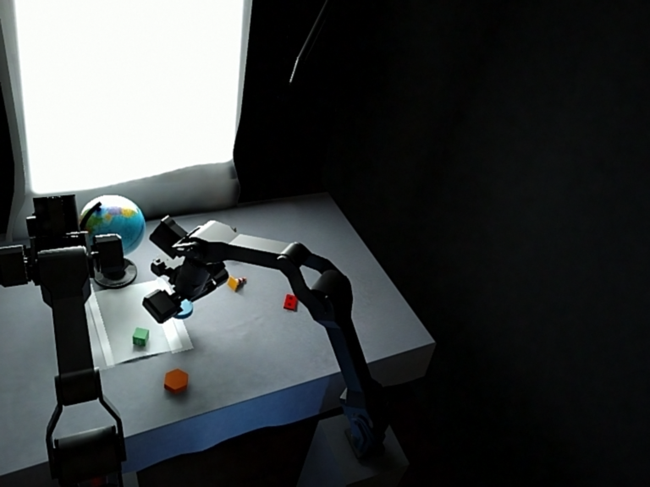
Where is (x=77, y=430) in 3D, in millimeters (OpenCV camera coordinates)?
(-456, 345, 1089)

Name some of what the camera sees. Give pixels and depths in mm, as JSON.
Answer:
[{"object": "orange hexagonal block", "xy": [173, 379], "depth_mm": 1188}]

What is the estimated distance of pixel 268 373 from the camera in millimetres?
1261

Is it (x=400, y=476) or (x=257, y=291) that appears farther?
(x=257, y=291)

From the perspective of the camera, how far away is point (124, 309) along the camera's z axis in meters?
1.312

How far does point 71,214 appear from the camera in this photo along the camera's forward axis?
852mm

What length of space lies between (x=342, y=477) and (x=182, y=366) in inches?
15.55

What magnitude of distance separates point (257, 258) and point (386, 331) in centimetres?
50.6

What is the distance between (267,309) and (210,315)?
13.3 centimetres

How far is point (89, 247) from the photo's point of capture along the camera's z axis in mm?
825

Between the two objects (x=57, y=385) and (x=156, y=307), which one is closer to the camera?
(x=57, y=385)

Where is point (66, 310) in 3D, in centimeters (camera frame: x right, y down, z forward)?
(-32.6, 8.5, 74.5)

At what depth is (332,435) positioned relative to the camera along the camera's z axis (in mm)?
1184

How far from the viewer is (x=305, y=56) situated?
1194 millimetres

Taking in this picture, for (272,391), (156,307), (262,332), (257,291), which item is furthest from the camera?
(257,291)

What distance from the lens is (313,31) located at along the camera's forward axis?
1214mm

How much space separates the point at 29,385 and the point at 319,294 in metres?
0.611

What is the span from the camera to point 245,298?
140.2 centimetres
